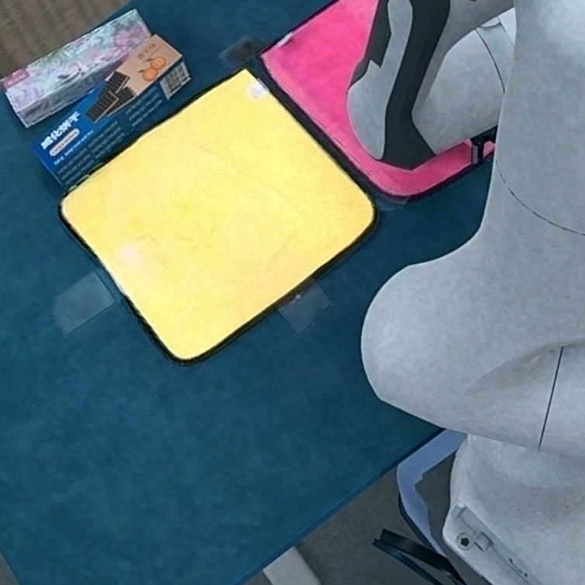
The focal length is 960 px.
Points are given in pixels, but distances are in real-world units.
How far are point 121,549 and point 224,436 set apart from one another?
6.15 inches

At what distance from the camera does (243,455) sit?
100.0 cm

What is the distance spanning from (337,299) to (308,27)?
37.7 cm

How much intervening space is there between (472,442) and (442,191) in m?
0.422

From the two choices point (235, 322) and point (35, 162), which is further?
point (35, 162)

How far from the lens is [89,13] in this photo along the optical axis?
1899 millimetres

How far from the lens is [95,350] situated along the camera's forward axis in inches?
42.45

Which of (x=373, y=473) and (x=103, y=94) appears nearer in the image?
(x=373, y=473)

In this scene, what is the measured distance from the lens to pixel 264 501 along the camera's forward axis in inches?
38.45

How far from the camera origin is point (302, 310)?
105.8 centimetres

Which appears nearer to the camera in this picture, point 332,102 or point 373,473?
point 373,473

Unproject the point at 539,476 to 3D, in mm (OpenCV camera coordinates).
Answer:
(178, 132, 687)

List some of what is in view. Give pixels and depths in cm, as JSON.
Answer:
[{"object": "yellow towel", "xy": [206, 202], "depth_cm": 113.2}]

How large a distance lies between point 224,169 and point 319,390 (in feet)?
0.995

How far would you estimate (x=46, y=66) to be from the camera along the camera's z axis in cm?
121.5

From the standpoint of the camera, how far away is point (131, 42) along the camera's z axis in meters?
1.209

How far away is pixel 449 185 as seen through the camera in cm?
109.0

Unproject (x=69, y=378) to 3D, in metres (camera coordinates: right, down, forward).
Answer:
(-0.250, 0.097, 1.069)
